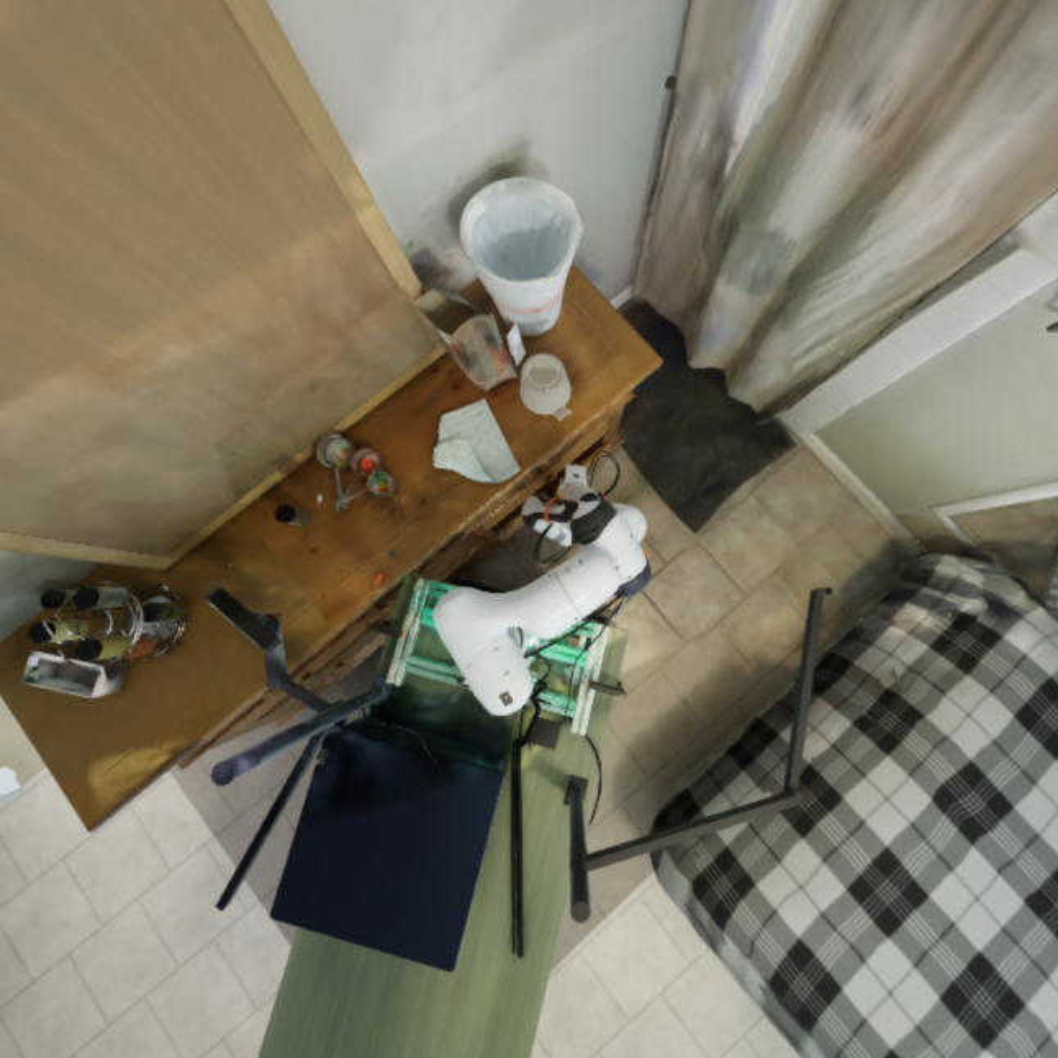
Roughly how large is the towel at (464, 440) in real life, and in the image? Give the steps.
Actual size ≈ 20.0 cm
Opposite edges: (450, 412), (484, 481)
Size in pixels = √((484 - 450)² + (481 - 412)²) = 77 px
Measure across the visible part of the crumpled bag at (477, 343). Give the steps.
Actual size ≈ 28.0 cm
Opposite edges: (439, 290), (504, 381)
Size in pixels = √((504 - 439)² + (381 - 290)²) = 112 px
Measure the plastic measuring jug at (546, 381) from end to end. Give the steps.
Actual size ≈ 15.5 cm
Opposite edges: (546, 353), (546, 414)
Size in pixels = 414 - 353 = 61 px
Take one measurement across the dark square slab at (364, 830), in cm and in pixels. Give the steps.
Actual size ≈ 40.0 cm
Opposite edges: (301, 813), (481, 864)
Size in pixels = √((481 - 301)² + (864 - 813)²) = 187 px
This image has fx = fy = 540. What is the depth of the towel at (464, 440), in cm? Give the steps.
Depth = focal length · actual size / size in pixels = 540 · 20.0 / 77 = 140.3 cm
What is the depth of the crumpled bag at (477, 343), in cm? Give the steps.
Depth = focal length · actual size / size in pixels = 540 · 28.0 / 112 = 135.0 cm
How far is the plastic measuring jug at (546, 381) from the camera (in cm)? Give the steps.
Depth = focal length · actual size / size in pixels = 540 · 15.5 / 61 = 137.2 cm
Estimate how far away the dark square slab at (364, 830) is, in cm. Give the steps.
Depth = focal length · actual size / size in pixels = 540 · 40.0 / 187 = 115.5 cm
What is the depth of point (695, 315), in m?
2.006
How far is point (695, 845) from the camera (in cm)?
145.9
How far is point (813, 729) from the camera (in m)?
1.515
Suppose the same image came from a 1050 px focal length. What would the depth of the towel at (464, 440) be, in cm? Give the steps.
Depth = focal length · actual size / size in pixels = 1050 · 20.0 / 77 = 272.7 cm
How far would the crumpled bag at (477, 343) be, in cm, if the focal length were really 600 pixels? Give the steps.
Depth = focal length · actual size / size in pixels = 600 · 28.0 / 112 = 150.0 cm
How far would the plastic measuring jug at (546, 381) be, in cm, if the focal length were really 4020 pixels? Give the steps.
Depth = focal length · actual size / size in pixels = 4020 · 15.5 / 61 = 1021.5 cm
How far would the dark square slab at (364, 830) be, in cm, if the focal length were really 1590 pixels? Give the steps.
Depth = focal length · actual size / size in pixels = 1590 · 40.0 / 187 = 340.1 cm
